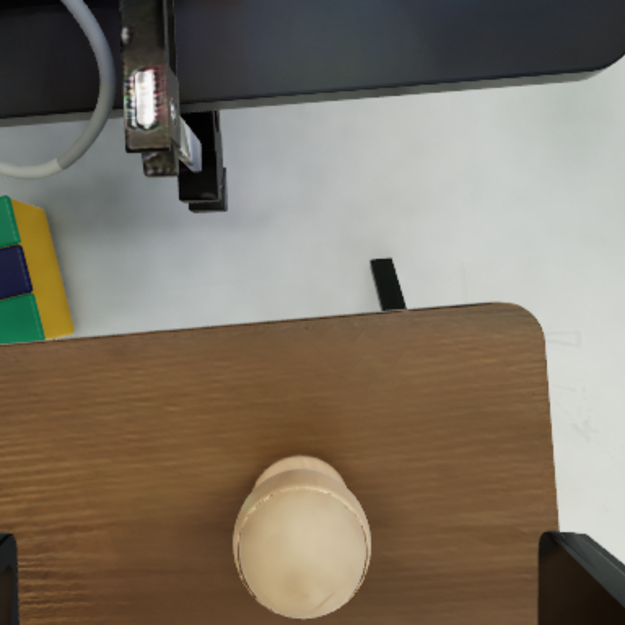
**Left or right of the gripper: the wooden egg cup at x=316, y=479? Use a full sentence.**
Relative to the gripper, the wooden egg cup at x=316, y=479 is on the right.

**How far is the wooden egg cup at x=316, y=479 beyond where the jaws currently end, along the gripper axis? Round it. Use a full sentence.**
Along the tool axis, the wooden egg cup at x=316, y=479 sits beyond the tool tip by 12 centimeters.

**Which horizontal and vertical shift centers the end effector on the surface at x=471, y=580? Round it. Use a full sentence.**
You point straight at the surface at x=471, y=580 after moving 8 centimeters right and 7 centimeters down.

